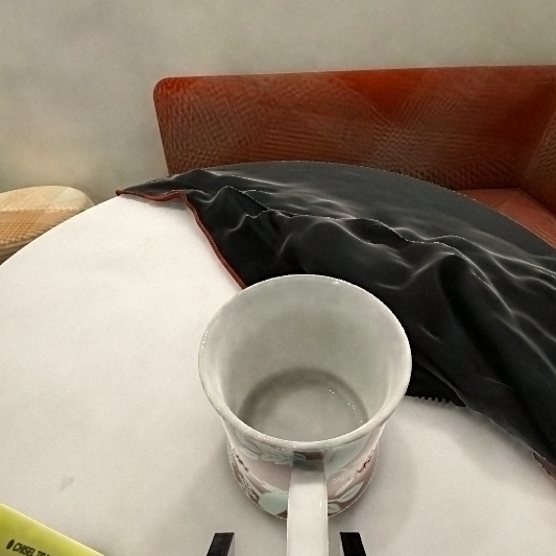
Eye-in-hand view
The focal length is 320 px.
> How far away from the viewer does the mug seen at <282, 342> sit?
approx. 20.0cm
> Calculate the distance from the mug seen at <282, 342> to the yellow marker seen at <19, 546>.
approx. 13.7cm
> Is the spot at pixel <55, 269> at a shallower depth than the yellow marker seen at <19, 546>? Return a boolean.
false
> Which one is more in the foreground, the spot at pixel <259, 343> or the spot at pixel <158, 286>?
the spot at pixel <259, 343>
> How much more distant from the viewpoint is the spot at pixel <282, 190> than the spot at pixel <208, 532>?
approx. 28.5cm
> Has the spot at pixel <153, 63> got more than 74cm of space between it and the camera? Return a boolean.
true
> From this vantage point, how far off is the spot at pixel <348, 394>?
approx. 20.7cm
